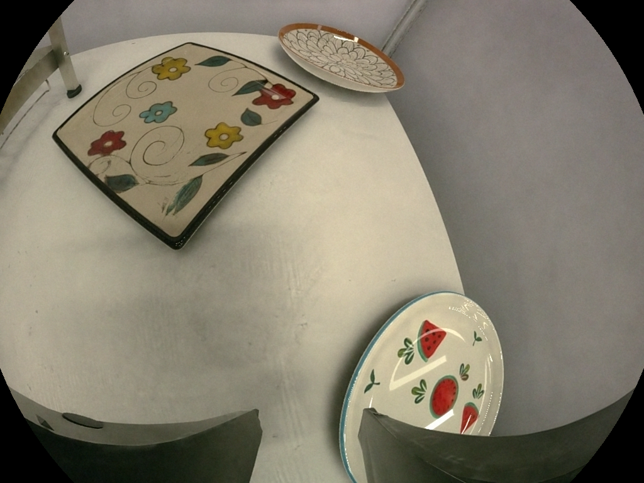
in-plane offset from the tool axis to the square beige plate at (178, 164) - Left: 0.110 meters, up: 0.106 meters.
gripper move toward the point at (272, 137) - Left: 0.037 meters, up: 0.126 meters, forward: 0.134 meters.
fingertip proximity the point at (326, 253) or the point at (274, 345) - The point at (274, 345).
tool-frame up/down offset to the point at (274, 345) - Down: 0.022 meters.
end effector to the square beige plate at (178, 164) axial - 0.108 meters.
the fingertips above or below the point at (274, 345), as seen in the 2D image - Below.
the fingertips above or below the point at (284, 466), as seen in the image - Above.
